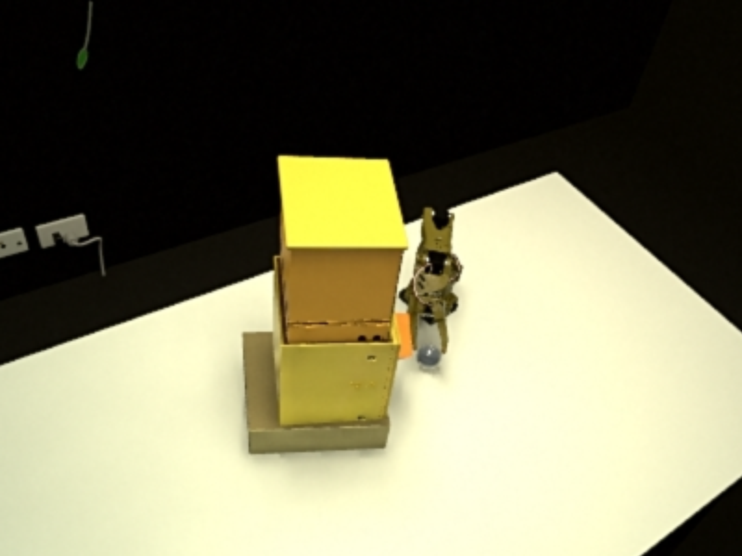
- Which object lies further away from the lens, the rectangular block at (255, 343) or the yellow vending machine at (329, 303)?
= rectangular block
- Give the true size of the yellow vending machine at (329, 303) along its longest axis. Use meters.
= 0.43
